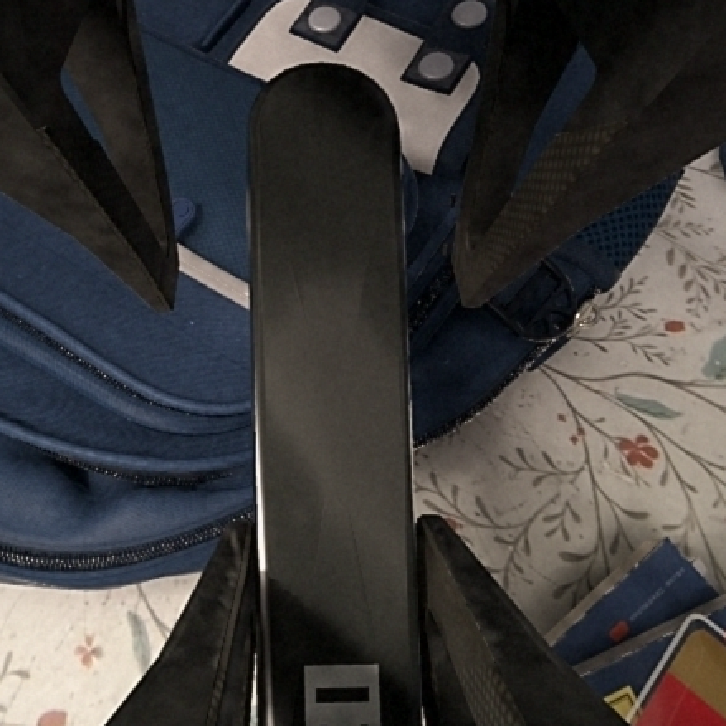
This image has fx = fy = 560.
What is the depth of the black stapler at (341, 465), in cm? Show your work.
True size ≈ 2.6 cm
Edges: (253, 469), (413, 463)
Apparent size = √((413 − 253)² + (469 − 463)²) = 160 px
Depth = focal length × true size ÷ apparent size = 560 × 2.6 ÷ 160 = 9.1 cm
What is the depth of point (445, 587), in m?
0.080
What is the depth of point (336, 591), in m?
0.087
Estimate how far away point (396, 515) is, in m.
0.089
